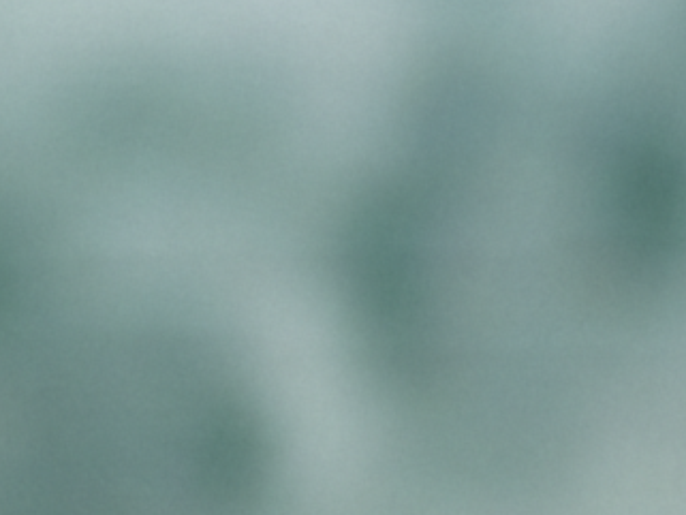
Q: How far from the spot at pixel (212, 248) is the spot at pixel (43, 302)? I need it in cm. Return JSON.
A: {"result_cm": 0.5}
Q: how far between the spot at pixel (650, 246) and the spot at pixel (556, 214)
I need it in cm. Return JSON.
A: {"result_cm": 0.3}
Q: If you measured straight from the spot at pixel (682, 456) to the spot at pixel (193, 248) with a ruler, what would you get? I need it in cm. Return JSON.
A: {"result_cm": 1.5}
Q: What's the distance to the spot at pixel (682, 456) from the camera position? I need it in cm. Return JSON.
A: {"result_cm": 7.0}
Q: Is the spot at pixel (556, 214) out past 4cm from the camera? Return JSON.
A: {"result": true}
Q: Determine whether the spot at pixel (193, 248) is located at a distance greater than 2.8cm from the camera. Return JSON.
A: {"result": true}
